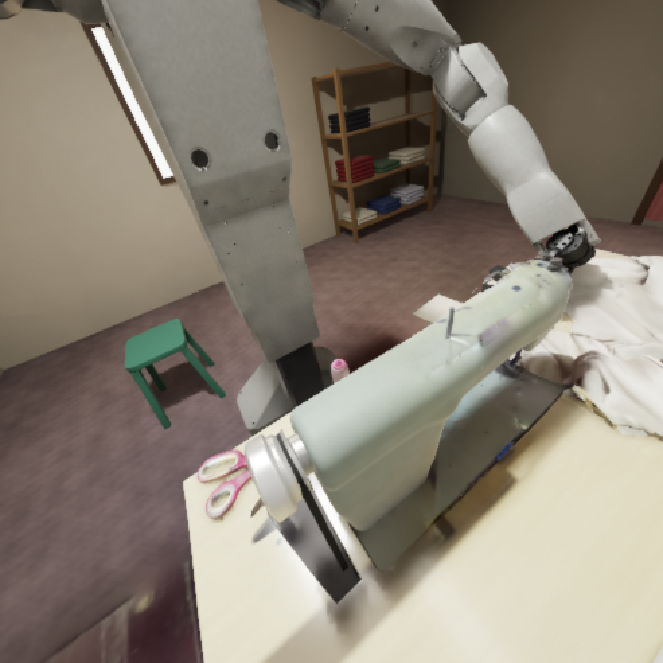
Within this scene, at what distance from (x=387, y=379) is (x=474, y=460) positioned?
10.16 inches

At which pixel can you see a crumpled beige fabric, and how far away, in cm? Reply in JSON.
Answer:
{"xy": [616, 389], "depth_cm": 47.3}

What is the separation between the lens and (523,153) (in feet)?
1.750

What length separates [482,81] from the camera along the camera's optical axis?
1.727 ft

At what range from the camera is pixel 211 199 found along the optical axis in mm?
445

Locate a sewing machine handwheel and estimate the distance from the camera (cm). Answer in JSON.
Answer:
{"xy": [260, 465], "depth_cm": 27.7}

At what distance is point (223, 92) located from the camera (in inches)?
14.32

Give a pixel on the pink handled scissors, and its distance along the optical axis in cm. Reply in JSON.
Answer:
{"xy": [231, 484], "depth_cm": 48.1}

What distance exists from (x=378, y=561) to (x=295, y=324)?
0.491m

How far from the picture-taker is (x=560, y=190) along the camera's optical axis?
20.53 inches

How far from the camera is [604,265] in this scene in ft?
2.224

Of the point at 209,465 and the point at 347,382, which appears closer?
the point at 347,382

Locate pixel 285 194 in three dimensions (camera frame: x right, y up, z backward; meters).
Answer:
(-0.098, 0.278, -0.531)

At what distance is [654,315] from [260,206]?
81.7 cm

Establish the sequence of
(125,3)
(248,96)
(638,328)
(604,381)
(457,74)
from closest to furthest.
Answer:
1. (125,3)
2. (248,96)
3. (604,381)
4. (457,74)
5. (638,328)

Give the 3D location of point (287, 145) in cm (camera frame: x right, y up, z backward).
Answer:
(-8.1, 31.9, -44.4)

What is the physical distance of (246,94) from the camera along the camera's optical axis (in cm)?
37.9

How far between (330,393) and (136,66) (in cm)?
47.1

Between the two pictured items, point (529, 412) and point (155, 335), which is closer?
point (529, 412)

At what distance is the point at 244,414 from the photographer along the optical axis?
1160mm

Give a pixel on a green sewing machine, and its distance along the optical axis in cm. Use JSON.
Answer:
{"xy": [383, 474], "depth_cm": 35.8}
